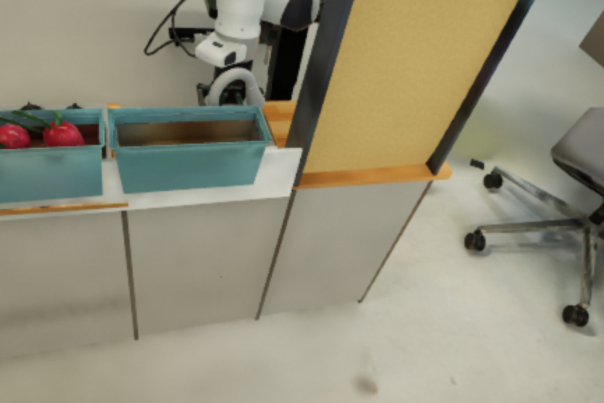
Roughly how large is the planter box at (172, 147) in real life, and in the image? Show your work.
Physical span ~ 24.9 cm
Opposite edges: (113, 151), (269, 142)
Span in the image = sqrt((269 - 113)**2 + (151 - 142)**2) = 156 px
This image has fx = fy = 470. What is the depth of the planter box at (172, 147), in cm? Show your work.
Depth = focal length * physical span / span in the image = 470 * 24.9 / 156 = 75.0 cm
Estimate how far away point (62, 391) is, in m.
1.146
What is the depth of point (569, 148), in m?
1.556
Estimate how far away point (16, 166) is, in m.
0.698
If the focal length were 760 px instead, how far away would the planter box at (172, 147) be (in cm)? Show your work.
Depth = focal length * physical span / span in the image = 760 * 24.9 / 156 = 121.3 cm
